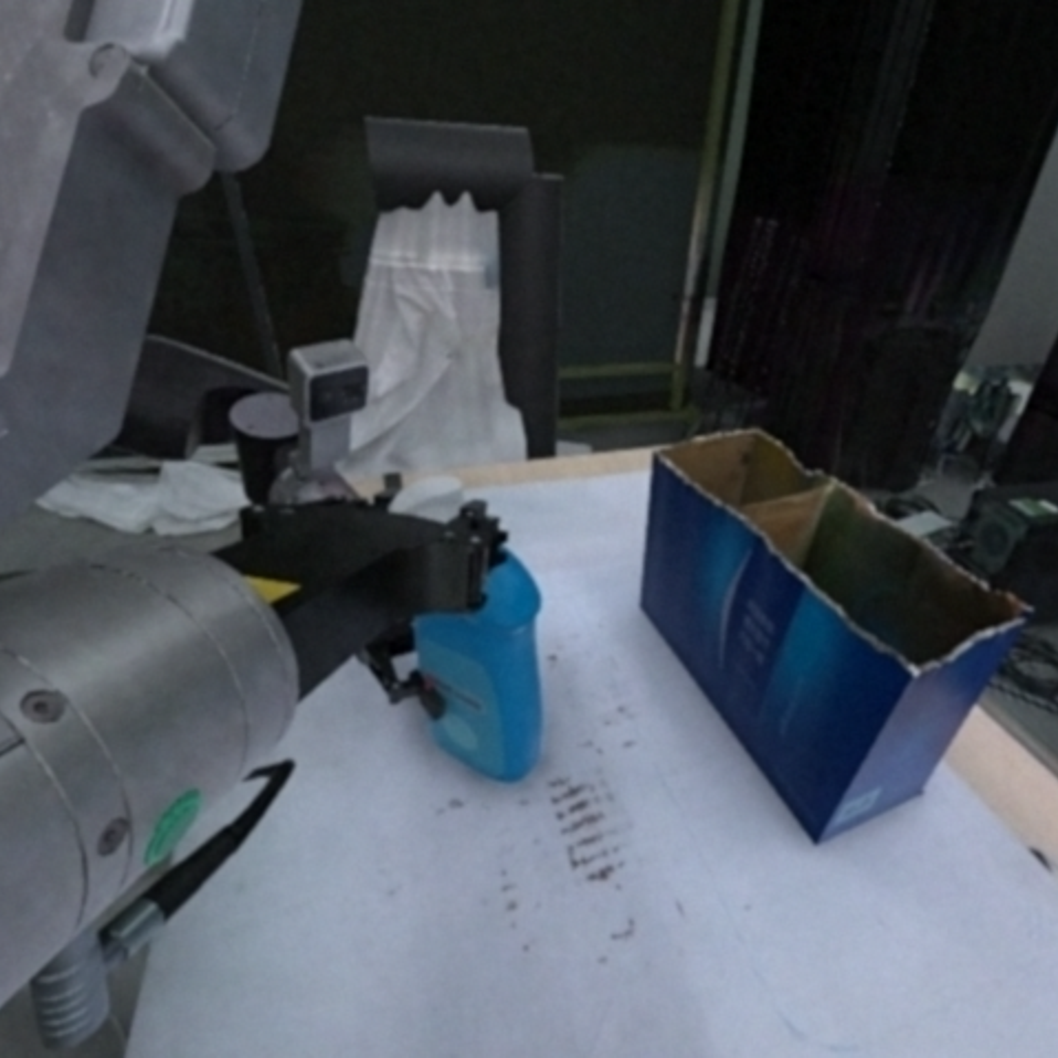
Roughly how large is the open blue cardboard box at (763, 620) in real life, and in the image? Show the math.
Actual span ≈ 25.4 cm
Edge pixels: (644, 542), (951, 744)
Span in the image = √((951 - 644)² + (744 - 542)²) = 367 px
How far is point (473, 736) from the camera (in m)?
0.385
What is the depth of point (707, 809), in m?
0.395
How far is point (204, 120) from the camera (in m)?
0.099
